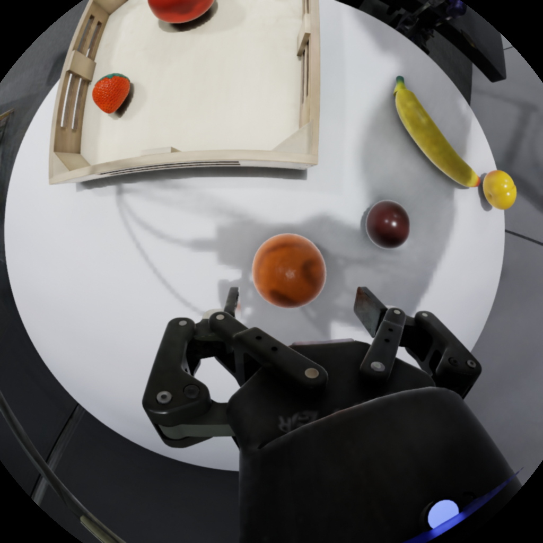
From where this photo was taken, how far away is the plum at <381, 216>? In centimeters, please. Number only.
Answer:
21
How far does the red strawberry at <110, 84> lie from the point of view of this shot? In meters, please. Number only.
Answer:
0.13
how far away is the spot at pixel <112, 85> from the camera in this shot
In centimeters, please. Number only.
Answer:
13
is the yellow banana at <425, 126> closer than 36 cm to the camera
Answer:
Yes.
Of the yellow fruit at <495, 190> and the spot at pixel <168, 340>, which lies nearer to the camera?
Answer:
spot at pixel <168, 340>
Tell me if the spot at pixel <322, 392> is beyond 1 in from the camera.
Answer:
Yes.
